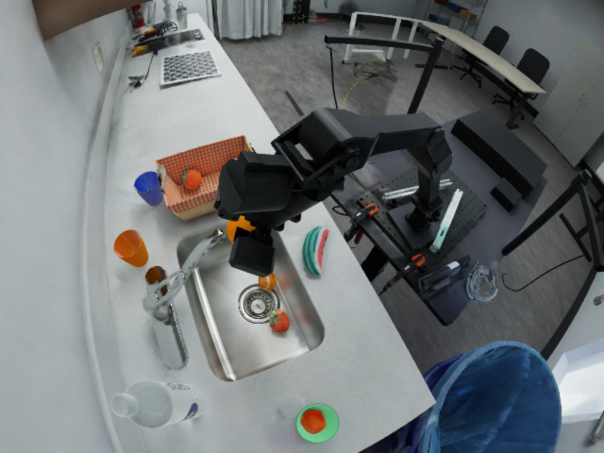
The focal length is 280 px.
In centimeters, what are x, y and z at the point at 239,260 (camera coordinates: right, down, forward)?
(-8.2, 4.5, 35.5)

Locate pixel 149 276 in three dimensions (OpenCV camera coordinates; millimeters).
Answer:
(-367, 119, 593)

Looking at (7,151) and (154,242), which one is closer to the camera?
(7,151)

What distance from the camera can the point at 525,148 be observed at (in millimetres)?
1071

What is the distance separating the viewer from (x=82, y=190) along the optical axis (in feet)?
1.981

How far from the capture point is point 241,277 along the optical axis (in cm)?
78.5

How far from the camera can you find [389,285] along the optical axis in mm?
752

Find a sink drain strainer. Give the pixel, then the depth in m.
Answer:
[256, 309], 0.769 m

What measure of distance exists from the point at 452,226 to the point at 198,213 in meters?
0.775

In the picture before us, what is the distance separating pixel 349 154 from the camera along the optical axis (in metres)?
0.271

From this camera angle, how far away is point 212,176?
30.81 inches

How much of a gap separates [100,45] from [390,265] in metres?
2.019

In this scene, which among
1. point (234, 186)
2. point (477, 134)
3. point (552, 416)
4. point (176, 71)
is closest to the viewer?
point (234, 186)

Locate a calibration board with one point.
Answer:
(181, 72)

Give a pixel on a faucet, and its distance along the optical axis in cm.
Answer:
[166,343], 51.0 cm

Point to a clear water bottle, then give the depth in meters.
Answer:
(189, 398), 0.373 meters

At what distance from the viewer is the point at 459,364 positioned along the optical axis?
57.7cm

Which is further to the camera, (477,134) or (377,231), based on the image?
(477,134)

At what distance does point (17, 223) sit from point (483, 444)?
4.955 feet

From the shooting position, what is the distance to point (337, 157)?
272mm

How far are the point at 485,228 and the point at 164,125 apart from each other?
124.5cm

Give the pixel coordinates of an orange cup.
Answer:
(134,256)

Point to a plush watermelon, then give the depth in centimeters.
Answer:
(319, 237), 65.4 centimeters
